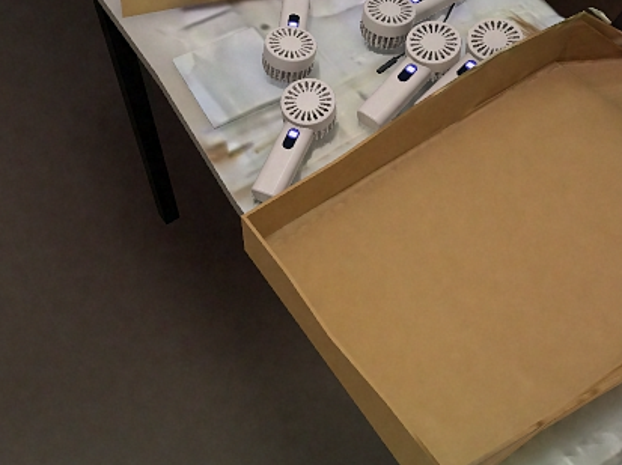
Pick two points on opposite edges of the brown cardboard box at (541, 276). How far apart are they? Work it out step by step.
True span ≈ 31.9 cm
Edge pixels: (421, 100), (616, 386)
Span in the image = √((616 - 421)² + (386 - 100)²) = 346 px
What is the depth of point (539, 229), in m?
0.812
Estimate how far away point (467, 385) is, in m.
0.734
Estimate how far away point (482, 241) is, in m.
0.812
